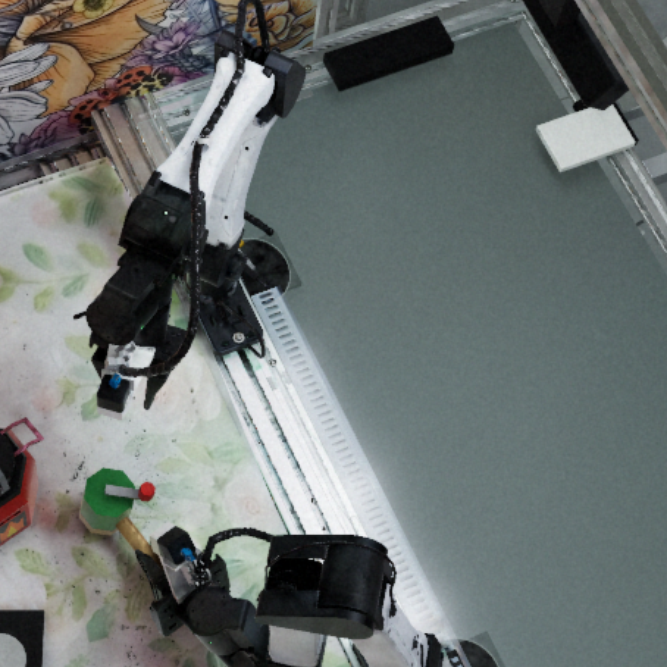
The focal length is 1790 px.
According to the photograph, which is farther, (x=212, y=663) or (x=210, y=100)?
(x=212, y=663)

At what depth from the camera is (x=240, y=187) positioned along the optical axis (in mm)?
2152

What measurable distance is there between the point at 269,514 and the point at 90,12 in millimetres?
678

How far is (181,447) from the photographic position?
2.26m

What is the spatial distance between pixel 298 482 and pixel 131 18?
2.104 feet

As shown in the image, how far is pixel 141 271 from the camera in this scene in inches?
76.00

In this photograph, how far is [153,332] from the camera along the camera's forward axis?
6.584ft

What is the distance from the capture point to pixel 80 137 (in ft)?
8.24

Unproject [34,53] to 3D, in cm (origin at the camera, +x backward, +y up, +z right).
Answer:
(-230.0, 36.0, -38.5)

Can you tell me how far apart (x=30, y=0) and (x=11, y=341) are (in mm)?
435

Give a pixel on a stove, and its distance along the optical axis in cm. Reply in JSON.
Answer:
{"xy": [19, 501], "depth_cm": 212.0}

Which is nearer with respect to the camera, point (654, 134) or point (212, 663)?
point (212, 663)

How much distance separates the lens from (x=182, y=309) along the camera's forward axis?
2.35 metres

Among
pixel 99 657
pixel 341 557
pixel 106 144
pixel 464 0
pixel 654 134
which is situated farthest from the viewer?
pixel 654 134

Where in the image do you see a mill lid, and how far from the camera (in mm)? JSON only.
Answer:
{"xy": [113, 500], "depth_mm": 2131}

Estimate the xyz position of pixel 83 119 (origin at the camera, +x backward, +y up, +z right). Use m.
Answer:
(-2.480, 0.297, -0.348)

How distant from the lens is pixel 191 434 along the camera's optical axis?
7.456 feet

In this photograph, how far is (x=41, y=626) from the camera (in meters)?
2.13

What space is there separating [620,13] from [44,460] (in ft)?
3.62
